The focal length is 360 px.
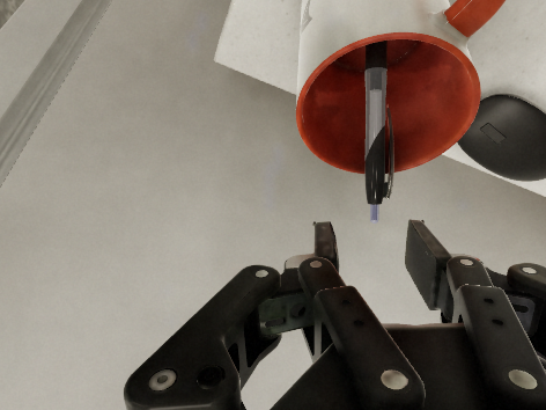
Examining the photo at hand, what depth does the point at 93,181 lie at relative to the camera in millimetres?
261

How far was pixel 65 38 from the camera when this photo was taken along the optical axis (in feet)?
1.031

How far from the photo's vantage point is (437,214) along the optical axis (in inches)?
14.96

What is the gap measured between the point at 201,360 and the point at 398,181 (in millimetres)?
341

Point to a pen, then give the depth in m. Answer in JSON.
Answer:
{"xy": [373, 146], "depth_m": 0.185}

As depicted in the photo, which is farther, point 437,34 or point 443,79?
point 443,79

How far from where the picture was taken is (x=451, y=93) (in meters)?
0.178

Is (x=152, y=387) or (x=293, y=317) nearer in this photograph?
(x=152, y=387)

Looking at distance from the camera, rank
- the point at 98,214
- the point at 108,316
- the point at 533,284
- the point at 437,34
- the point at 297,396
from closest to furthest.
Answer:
1. the point at 297,396
2. the point at 533,284
3. the point at 437,34
4. the point at 108,316
5. the point at 98,214

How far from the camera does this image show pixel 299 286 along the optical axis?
122 mm

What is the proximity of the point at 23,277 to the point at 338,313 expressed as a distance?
0.200 metres

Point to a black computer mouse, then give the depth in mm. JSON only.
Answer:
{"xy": [497, 141], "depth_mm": 263}

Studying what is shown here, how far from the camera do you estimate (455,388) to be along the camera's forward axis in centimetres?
7.4

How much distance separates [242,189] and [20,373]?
176 millimetres

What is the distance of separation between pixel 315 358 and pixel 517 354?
5.6 centimetres

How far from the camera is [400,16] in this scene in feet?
0.447

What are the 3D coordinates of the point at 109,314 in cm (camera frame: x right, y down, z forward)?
(-9.4, 6.4, 22.3)

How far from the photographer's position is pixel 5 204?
234mm

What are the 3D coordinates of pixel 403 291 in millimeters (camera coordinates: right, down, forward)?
(115, 76, 310)
